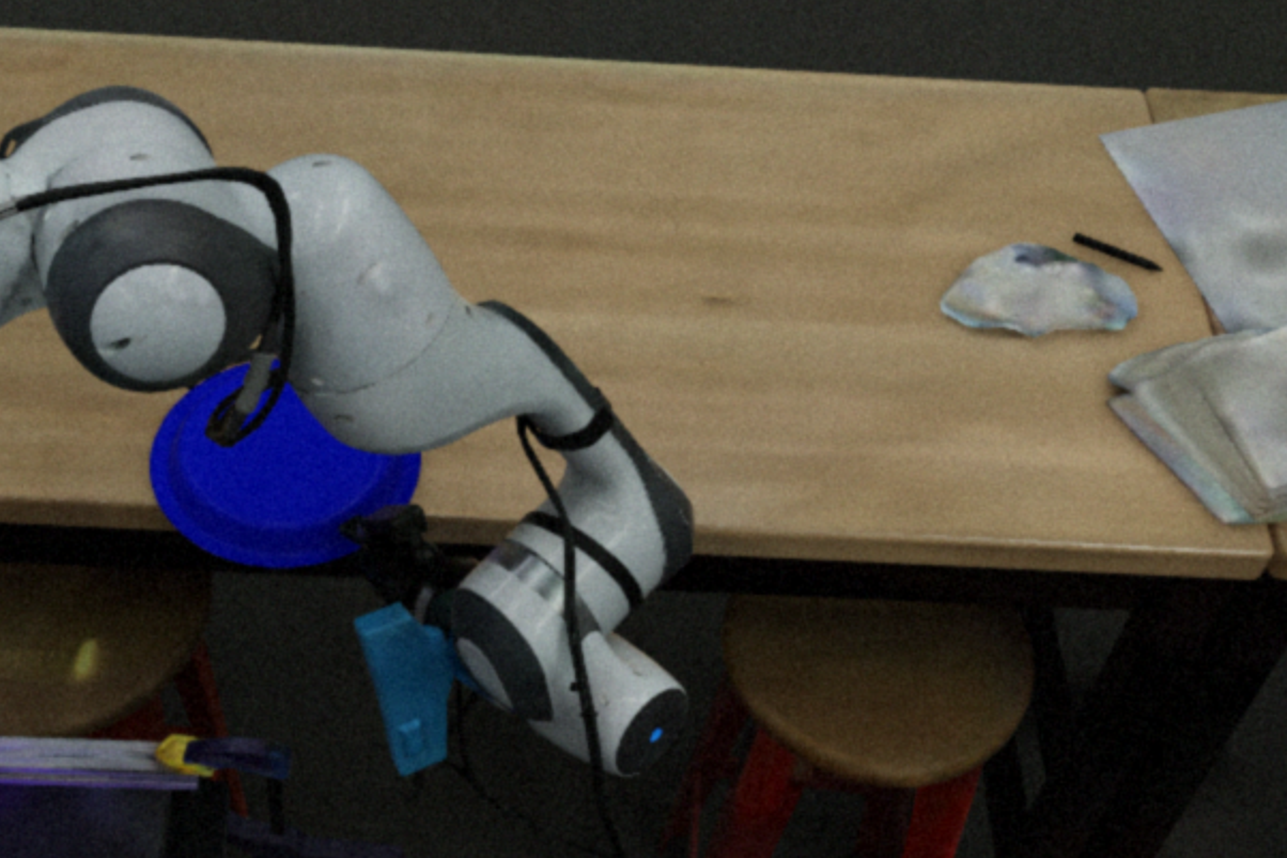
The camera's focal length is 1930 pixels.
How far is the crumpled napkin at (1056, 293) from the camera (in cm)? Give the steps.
Physical size ≈ 16.6 cm
Endpoints: (955, 276), (1136, 308)
Size in pixels = √((1136 − 955)² + (308 − 276)²) = 184 px
Distance from the camera = focal length × physical size ÷ size in pixels = 1930 × 16.6 ÷ 184 = 174.1 cm
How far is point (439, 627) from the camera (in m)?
1.391
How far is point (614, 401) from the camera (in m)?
1.664
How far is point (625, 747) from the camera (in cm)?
127.0
